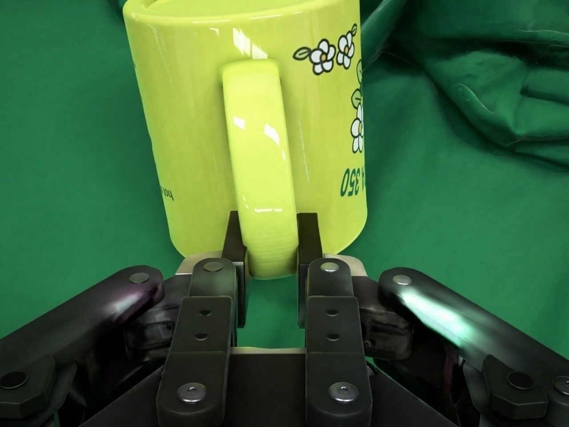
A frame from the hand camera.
Prompt: Next, the distance between the point at [119, 192] and the point at [556, 318]. Measure in centimeters.
Response: roughly 21.2cm

Prompt: What is the distance between the camera and the point at [55, 234] (centimeters)?
Response: About 28.6cm from the camera.

Prompt: Which is closer: the point at [432, 324], the point at [502, 296]?
Response: Looks like the point at [432, 324].

Prompt: How far away does the point at [119, 192] sit from the point where this was shot (centimeters)?
Response: 29.2cm or so.

